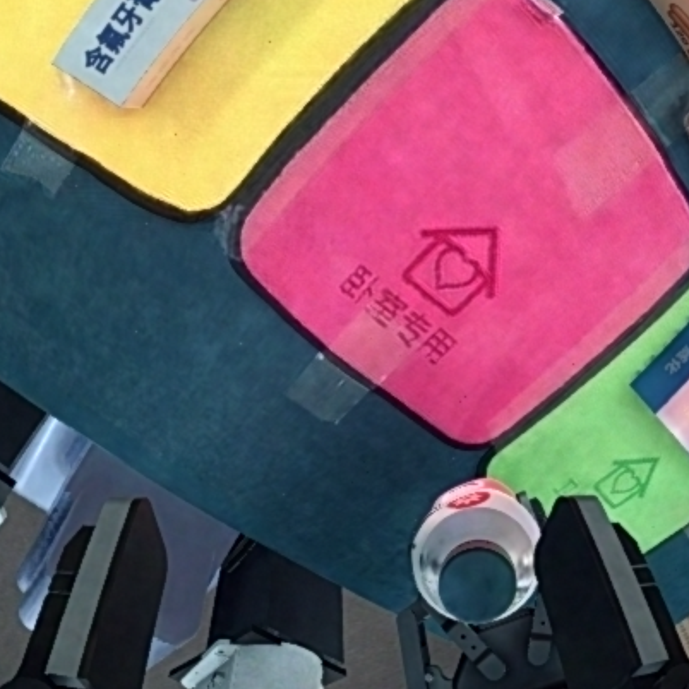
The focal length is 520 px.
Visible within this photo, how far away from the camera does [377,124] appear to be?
32.9cm

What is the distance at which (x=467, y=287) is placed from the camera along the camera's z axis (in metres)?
0.382

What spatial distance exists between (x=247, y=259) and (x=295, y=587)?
493mm

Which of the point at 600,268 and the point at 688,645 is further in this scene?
the point at 688,645

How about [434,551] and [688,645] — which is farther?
[688,645]

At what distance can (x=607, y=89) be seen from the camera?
0.315m

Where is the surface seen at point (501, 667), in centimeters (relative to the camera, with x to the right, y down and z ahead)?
(9.1, 17.5, 24.1)

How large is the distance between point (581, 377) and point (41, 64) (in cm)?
48.6

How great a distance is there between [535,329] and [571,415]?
9.8 centimetres

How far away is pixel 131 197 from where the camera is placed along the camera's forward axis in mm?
342

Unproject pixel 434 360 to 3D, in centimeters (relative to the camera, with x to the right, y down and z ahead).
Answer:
(7.1, 1.2, 40.8)

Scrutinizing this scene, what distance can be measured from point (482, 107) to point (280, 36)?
0.138m

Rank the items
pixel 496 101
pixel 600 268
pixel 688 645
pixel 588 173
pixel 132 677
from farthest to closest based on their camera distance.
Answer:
pixel 688 645 → pixel 600 268 → pixel 588 173 → pixel 496 101 → pixel 132 677

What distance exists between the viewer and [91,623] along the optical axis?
6.0 centimetres

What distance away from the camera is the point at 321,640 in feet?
2.036

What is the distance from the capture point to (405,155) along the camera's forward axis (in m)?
0.339

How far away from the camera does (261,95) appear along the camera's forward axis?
0.318 metres
